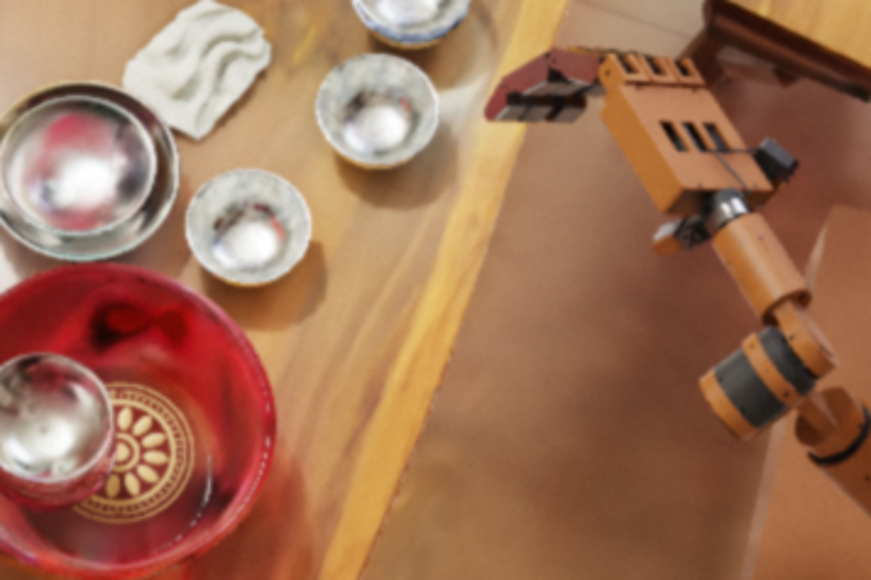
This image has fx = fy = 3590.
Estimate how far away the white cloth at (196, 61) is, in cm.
362.6
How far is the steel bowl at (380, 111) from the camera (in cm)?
346.9
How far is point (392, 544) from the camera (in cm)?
413.5
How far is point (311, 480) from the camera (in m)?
3.369
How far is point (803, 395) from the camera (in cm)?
308.6
